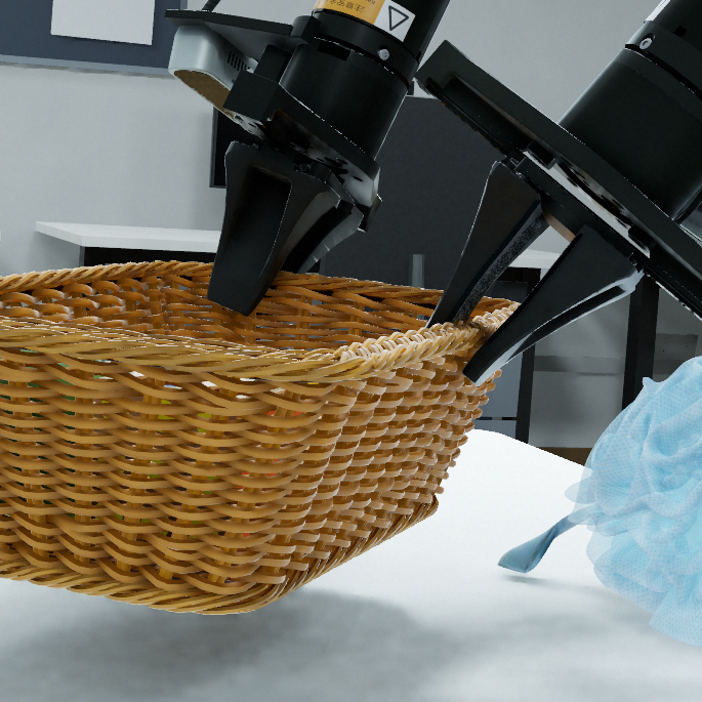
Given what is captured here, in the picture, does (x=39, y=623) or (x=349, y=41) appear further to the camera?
(x=349, y=41)

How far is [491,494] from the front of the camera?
1.025 meters

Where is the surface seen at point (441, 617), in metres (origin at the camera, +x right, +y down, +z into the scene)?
(0.038, 0.111, 0.732)

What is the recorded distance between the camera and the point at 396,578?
0.797 metres

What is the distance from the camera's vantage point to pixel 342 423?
1.807ft

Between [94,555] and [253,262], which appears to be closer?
[94,555]

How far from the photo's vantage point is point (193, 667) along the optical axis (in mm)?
636

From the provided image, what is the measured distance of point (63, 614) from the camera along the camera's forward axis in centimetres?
69.6

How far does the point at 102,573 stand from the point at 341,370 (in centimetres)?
11.8

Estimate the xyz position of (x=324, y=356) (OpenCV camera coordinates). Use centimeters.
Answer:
(-0.8, 0.2, 52.4)

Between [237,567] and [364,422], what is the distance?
6.3 cm

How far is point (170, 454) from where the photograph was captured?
0.546m

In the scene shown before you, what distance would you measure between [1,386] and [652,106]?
0.255 m

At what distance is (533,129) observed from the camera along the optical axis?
25.38 inches

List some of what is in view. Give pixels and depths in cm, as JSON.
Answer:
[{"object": "light blue bath puff", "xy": [674, 480], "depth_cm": 73.0}, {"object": "brown wicker basket", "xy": [377, 429], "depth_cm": 60.3}]

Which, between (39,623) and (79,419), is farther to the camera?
(39,623)

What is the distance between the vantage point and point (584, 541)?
0.908 m

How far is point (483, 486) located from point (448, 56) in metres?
0.431
